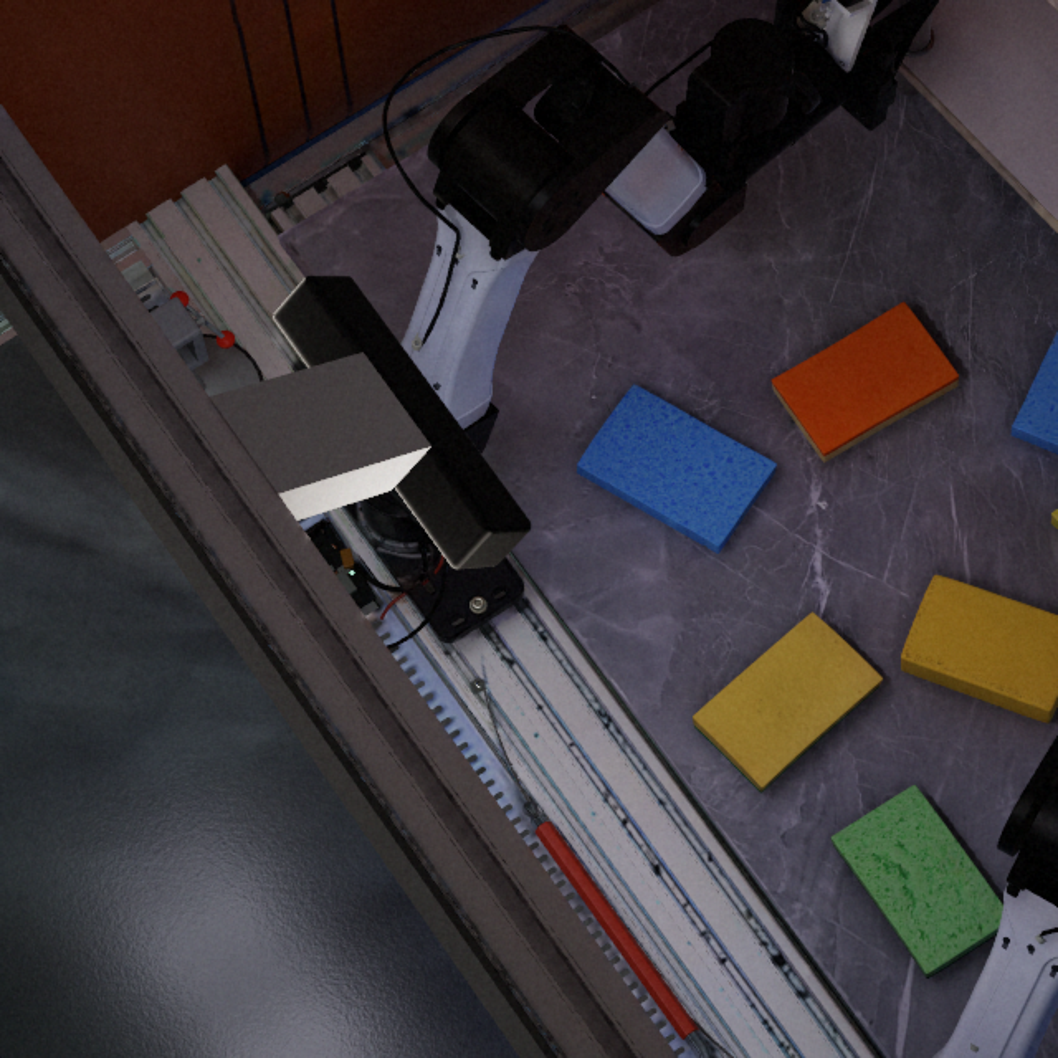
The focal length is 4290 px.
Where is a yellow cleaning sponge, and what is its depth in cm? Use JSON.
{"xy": [981, 632], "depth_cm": 294.7}
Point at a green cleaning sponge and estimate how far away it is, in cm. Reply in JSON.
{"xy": [901, 838], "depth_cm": 290.0}
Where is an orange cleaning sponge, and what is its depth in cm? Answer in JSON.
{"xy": [890, 390], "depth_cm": 302.8}
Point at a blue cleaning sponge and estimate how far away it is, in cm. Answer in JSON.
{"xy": [703, 485], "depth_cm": 301.3}
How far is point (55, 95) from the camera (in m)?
2.923
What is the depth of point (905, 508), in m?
3.015
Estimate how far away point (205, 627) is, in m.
3.004
